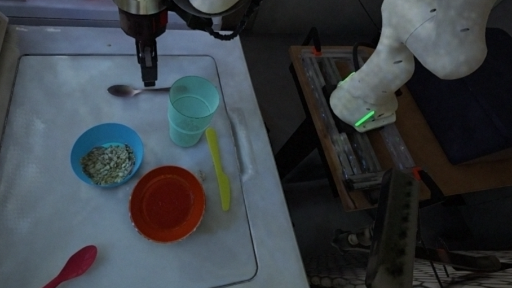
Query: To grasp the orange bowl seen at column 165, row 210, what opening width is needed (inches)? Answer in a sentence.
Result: A grasp on the orange bowl seen at column 165, row 210 requires a jaw opening of about 4.7 inches.
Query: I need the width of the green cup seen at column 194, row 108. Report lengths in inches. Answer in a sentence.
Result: The true width of the green cup seen at column 194, row 108 is 3.3 inches.
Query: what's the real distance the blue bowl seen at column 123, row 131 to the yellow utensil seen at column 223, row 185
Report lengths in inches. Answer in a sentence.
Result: The vector from the blue bowl seen at column 123, row 131 to the yellow utensil seen at column 223, row 185 has a length of 8.6 inches.
